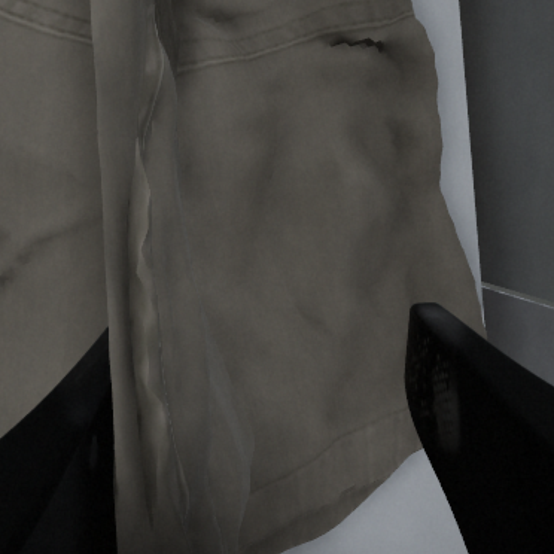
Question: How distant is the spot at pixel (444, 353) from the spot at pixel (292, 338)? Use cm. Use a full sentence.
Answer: The spot at pixel (292, 338) and the spot at pixel (444, 353) sit about 14.0 cm from each other.

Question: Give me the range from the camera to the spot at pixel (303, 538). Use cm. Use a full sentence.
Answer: The depth of the spot at pixel (303, 538) is 25.9 cm.

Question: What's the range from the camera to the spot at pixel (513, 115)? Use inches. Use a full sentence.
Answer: The z-distance from the camera to the spot at pixel (513, 115) is 10.1 in.

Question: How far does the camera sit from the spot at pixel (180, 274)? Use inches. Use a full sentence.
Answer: Seen from the camera, the spot at pixel (180, 274) lies at a depth of 3.7 in.

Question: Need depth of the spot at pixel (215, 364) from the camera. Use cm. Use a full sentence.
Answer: Seen from the camera, the spot at pixel (215, 364) lies at a depth of 18.3 cm.

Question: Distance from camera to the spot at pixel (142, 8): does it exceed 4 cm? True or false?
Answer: true

